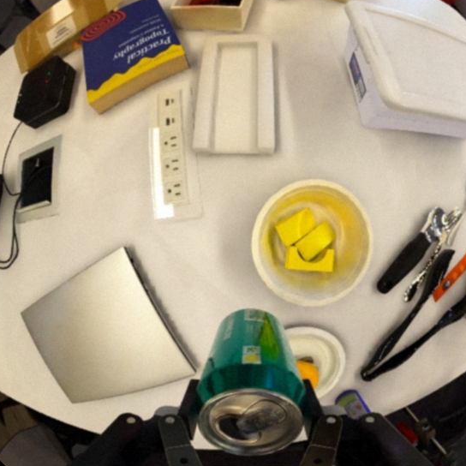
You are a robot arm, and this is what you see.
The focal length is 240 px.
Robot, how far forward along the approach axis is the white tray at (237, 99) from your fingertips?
19 centimetres.
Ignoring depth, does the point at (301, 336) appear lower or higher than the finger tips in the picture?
Higher.
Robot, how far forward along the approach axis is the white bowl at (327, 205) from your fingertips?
18 centimetres.
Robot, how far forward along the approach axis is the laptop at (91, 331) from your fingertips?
18 centimetres.
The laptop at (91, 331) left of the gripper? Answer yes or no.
Yes.
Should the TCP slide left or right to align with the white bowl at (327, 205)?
Right.
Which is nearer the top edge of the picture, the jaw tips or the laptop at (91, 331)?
The laptop at (91, 331).
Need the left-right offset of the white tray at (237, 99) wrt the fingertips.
2 centimetres left.
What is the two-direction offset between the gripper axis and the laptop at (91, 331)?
27 centimetres left / 7 centimetres down.
